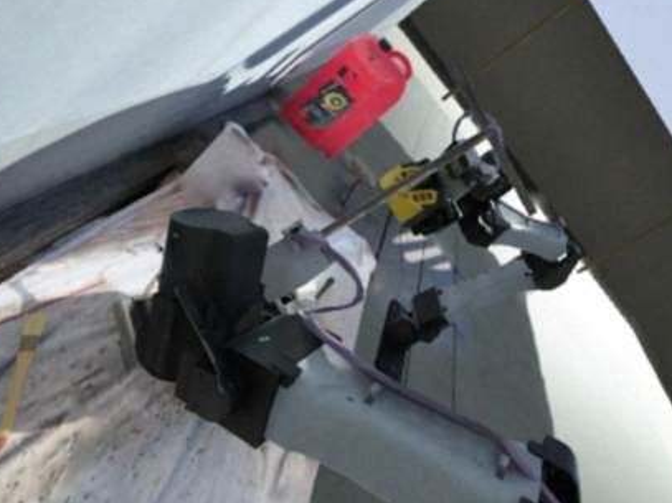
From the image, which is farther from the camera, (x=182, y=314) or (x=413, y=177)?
(x=413, y=177)

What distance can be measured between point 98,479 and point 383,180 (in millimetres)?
397

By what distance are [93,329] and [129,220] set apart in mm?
161

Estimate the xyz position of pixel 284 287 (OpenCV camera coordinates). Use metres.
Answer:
(-0.039, 0.028, 0.460)

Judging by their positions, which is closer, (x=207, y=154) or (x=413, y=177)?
(x=413, y=177)

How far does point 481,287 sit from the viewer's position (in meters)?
0.810

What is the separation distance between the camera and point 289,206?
93.2cm

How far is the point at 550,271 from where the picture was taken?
731 mm

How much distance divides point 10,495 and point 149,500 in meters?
0.113

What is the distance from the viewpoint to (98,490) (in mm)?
525

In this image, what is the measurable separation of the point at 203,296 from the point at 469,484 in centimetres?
22.9

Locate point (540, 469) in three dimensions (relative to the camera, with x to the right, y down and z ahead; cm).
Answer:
(14.0, 14.0, 27.7)

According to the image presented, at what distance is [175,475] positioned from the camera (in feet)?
1.869

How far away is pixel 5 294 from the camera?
54.6 cm

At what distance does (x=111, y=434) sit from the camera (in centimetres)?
55.2

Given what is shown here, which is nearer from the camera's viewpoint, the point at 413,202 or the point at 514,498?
the point at 514,498

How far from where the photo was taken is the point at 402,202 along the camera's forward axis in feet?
1.545
